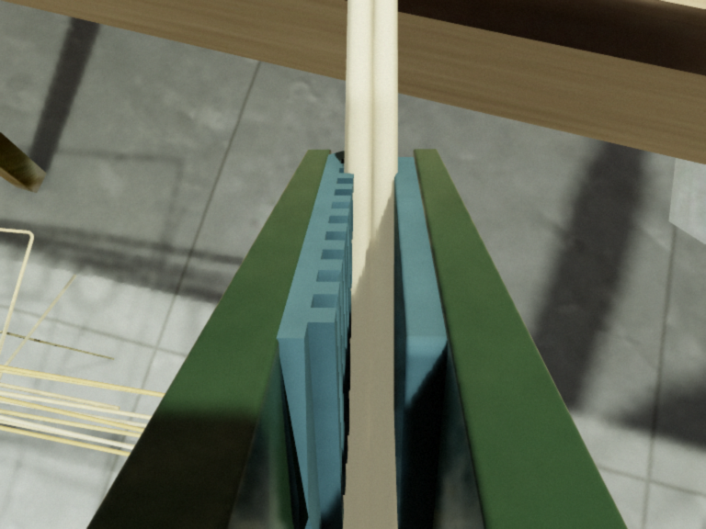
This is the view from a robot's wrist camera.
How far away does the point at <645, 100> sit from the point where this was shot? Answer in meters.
around 0.215 meters
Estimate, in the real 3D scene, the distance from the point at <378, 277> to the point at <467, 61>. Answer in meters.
around 0.186 meters
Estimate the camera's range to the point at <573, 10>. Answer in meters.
around 0.178 meters
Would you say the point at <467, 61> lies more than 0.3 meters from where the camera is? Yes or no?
no
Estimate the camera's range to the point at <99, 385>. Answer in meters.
around 0.387 meters
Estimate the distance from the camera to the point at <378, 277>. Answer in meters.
around 0.067 meters
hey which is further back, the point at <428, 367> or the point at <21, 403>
the point at <21, 403>
